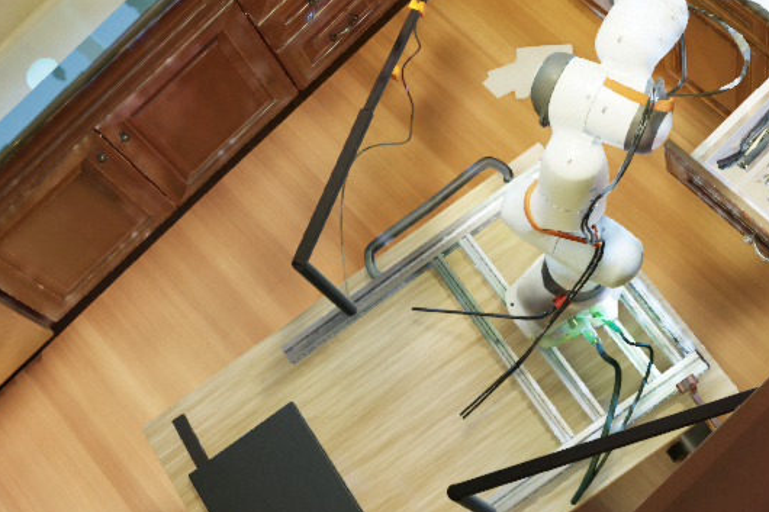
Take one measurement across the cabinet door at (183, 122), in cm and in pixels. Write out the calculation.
Physical size ≈ 43.2 cm
Edge pixels: (137, 166), (265, 46)
Size in the image = √((265 − 137)² + (166 − 46)²) = 175 px
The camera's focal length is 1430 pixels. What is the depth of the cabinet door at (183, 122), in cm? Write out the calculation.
Distance from the camera = focal length × physical size / size in the image = 1430 × 43.2 / 175 = 353.0 cm
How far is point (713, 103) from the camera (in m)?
3.404
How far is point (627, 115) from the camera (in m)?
2.154
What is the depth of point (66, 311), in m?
3.755
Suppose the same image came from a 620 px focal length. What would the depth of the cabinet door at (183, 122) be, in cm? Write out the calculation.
Distance from the camera = focal length × physical size / size in the image = 620 × 43.2 / 175 = 153.1 cm
